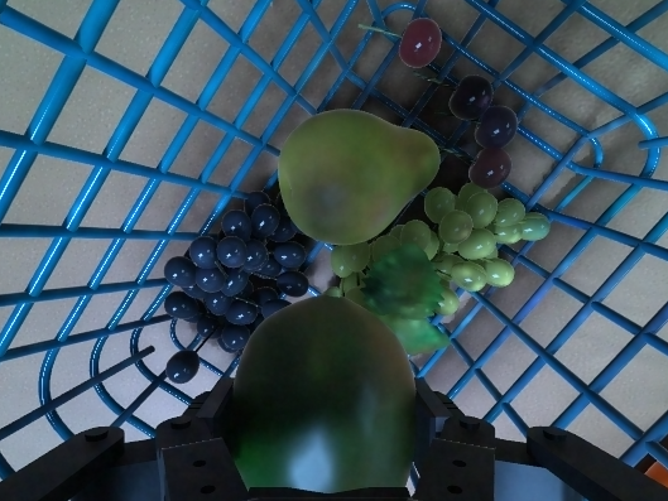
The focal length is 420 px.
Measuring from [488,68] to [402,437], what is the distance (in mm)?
198

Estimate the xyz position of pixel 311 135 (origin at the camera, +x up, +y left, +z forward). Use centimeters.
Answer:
(5.3, 1.1, 19.1)

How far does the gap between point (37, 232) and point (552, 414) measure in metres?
0.295

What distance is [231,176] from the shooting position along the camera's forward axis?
0.261 m

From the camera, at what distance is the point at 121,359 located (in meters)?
0.286

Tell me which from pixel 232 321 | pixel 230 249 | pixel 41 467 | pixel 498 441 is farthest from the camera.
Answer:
pixel 232 321

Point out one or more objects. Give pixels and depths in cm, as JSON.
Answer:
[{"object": "green grapes", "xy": [418, 279], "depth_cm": 20.4}, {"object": "cherry", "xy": [493, 174], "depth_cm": 22.5}, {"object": "green fruit", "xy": [357, 164], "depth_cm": 18.5}]

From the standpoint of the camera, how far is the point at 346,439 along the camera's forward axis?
0.111m

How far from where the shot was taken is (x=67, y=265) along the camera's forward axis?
0.278m

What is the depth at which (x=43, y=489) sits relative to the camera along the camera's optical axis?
7.5cm

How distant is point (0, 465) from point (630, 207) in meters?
0.337

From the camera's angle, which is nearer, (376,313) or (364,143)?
(364,143)

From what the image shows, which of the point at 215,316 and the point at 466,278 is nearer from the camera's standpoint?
the point at 466,278

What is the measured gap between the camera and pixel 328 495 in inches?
3.13

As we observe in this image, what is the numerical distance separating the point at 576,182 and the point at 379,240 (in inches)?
4.81

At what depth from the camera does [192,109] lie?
0.515 ft

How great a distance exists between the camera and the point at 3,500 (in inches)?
2.82

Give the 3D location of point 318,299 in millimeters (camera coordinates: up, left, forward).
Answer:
(-16, 5, 134)
